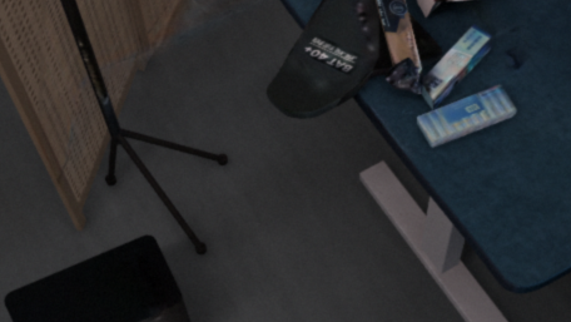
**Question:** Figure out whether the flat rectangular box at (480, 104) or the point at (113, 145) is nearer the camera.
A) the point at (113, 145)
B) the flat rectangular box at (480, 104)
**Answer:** B)

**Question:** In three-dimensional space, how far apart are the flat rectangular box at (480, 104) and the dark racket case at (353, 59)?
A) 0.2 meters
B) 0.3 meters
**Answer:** A)

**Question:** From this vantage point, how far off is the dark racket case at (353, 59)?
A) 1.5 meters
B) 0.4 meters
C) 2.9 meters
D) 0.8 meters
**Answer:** A)

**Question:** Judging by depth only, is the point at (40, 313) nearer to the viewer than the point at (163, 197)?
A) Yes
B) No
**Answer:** A)

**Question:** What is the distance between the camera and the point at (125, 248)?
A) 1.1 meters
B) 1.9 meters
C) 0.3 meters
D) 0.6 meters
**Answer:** B)

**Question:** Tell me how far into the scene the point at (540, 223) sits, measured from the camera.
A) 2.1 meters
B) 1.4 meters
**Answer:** B)

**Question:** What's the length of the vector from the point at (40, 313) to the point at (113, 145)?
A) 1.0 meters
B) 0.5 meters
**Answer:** B)

